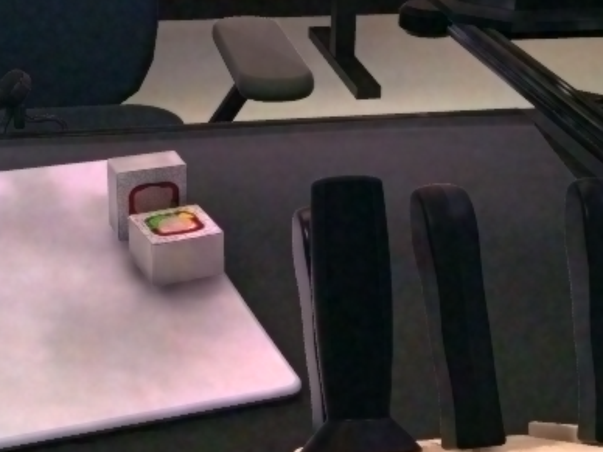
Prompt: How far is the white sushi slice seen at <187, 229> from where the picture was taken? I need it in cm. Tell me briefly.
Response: I'd estimate 56.4 cm.

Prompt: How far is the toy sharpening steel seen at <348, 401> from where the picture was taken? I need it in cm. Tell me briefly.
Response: I'd estimate 22.8 cm.

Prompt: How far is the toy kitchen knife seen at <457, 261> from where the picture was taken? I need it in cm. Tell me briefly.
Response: I'd estimate 23.6 cm.

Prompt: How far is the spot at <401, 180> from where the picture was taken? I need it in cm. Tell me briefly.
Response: I'd estimate 70.4 cm.

